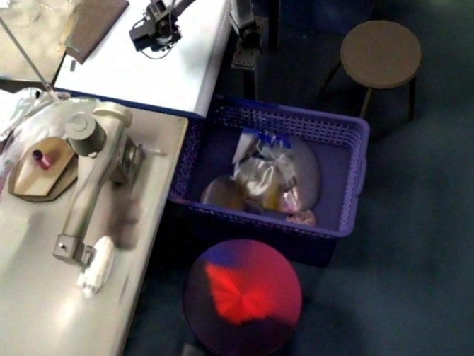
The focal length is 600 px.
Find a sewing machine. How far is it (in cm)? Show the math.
Pixel: (81, 207)
Edges: (72, 265), (125, 107)
Span in pixels = √((125 − 72)² + (265 − 107)²) = 167 px
Real span ≈ 48.4 cm
Distance = focal length × real span ÷ span in pixels = 600 × 48.4 ÷ 167 = 173.9 cm
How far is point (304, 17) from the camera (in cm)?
284.4
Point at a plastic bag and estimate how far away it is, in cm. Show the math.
Pixel: (263, 162)
Edges: (234, 164), (320, 178)
Span in pixels = √((320 − 234)² + (178 − 164)²) = 87 px
Real span ≈ 31.4 cm
Distance = focal length × real span ÷ span in pixels = 600 × 31.4 ÷ 87 = 216.6 cm
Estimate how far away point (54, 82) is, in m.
2.11
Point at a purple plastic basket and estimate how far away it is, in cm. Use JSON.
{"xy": [211, 158], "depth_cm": 228.7}
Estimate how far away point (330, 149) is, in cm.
223.5
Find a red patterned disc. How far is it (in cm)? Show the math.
Pixel: (257, 308)
Edges: (182, 299), (302, 299)
Span in pixels = 302 − 182 = 120 px
Real span ≈ 39.3 cm
Distance = focal length × real span ÷ span in pixels = 600 × 39.3 ÷ 120 = 196.5 cm
